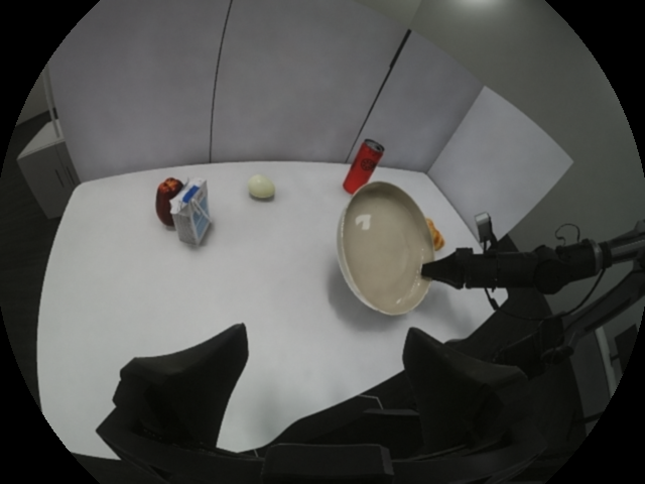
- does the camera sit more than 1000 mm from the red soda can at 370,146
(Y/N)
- N
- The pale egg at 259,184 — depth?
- 446 mm
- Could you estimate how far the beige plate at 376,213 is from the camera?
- 362 mm
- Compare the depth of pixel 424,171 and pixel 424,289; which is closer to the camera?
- pixel 424,289
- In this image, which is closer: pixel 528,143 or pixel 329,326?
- pixel 329,326
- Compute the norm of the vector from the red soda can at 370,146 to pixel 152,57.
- 513 mm
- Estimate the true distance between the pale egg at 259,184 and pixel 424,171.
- 707 mm
